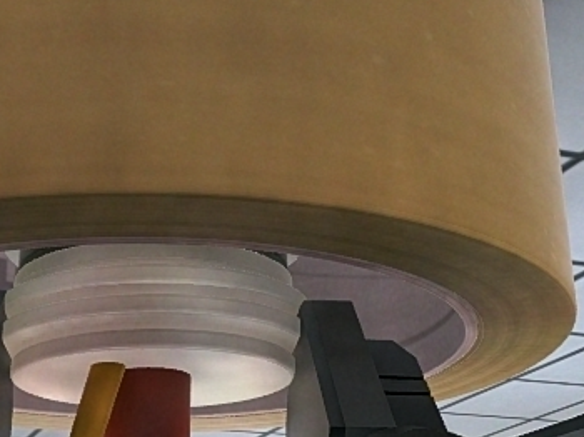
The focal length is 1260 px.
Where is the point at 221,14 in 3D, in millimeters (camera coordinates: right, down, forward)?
(-6, -18, 109)

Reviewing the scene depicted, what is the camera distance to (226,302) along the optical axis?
0.463ft

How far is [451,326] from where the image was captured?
0.506 feet

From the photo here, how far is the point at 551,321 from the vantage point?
5.51 inches

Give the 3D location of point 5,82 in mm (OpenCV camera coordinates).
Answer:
(-24, -12, 106)

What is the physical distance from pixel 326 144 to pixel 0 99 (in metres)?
0.028

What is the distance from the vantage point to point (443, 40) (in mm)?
120

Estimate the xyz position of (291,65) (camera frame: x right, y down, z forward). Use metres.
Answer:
(0.000, -0.013, 0.109)

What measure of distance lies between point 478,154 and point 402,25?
0.045ft

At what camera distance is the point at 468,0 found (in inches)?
4.90

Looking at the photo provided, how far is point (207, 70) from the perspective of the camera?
0.107 m

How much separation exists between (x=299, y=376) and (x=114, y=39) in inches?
2.23

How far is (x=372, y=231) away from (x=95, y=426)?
0.048 m

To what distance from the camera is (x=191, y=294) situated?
0.459 feet

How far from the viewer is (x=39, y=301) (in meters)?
0.145

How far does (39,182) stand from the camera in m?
0.102
